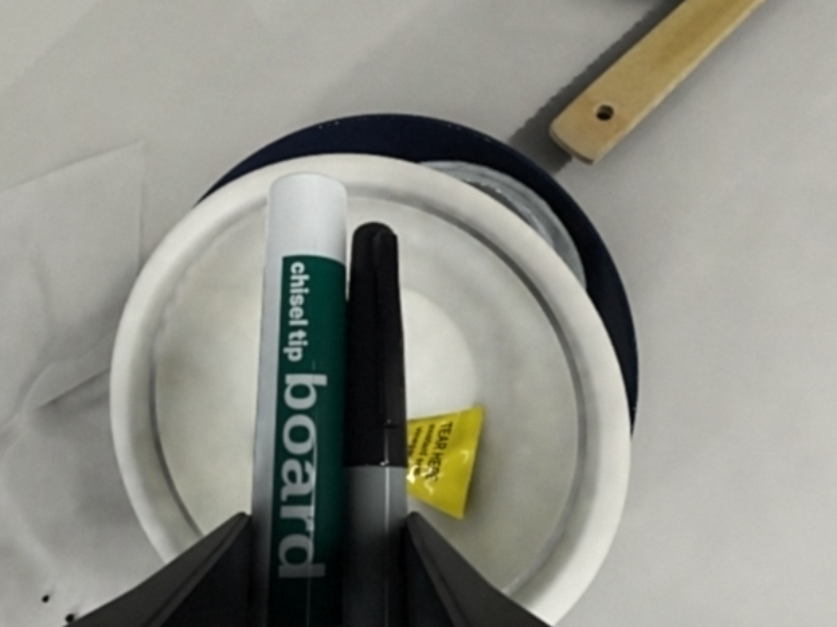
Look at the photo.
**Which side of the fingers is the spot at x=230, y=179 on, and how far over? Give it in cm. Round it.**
4 cm left.

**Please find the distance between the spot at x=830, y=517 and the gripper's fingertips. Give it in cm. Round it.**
21 cm.

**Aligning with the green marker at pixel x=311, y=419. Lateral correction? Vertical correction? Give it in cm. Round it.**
0 cm left, 2 cm up.

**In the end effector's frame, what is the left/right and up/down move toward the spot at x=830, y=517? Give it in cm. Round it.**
18 cm right, 9 cm down.

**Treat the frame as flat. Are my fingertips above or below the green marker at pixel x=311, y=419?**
Below.

